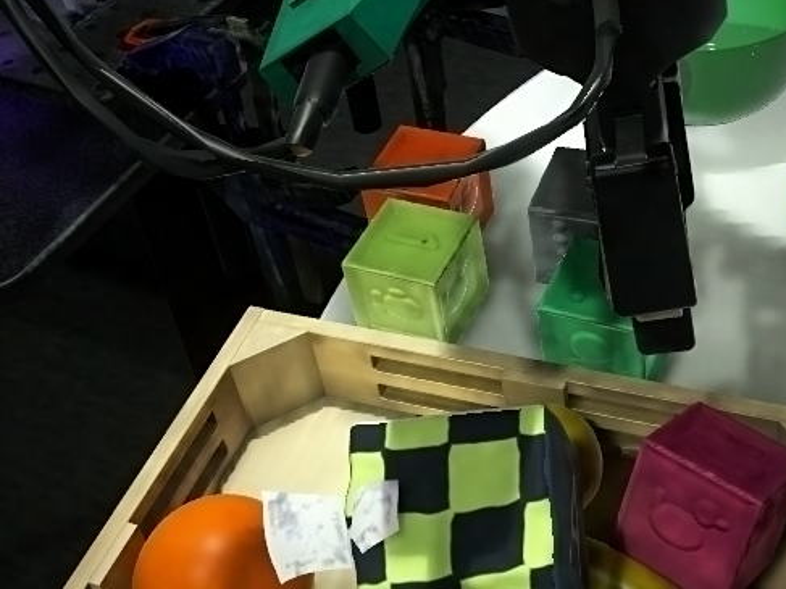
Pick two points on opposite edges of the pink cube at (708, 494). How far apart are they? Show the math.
Physical size ≈ 7.5 cm
Endpoints: (673, 584), (738, 421)
Size in pixels = √((738 − 673)² + (584 − 421)²) = 175 px
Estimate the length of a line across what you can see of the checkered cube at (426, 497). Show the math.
Physical size ≈ 12.1 cm
Endpoints: (261, 497), (582, 497)
Size in pixels = 582 − 261 = 321 px
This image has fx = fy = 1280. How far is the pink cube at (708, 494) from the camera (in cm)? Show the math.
Depth = focal length × physical size ÷ size in pixels = 1280 × 7.5 ÷ 175 = 54.9 cm
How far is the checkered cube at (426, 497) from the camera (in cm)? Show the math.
Depth = focal length × physical size ÷ size in pixels = 1280 × 12.1 ÷ 321 = 48.2 cm
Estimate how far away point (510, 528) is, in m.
0.452
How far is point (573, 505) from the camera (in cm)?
48.4
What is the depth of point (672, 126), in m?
0.441
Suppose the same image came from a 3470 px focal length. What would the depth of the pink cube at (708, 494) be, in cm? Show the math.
Depth = focal length × physical size ÷ size in pixels = 3470 × 7.5 ÷ 175 = 148.7 cm
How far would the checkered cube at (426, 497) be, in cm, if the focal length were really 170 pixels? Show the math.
Depth = focal length × physical size ÷ size in pixels = 170 × 12.1 ÷ 321 = 6.4 cm
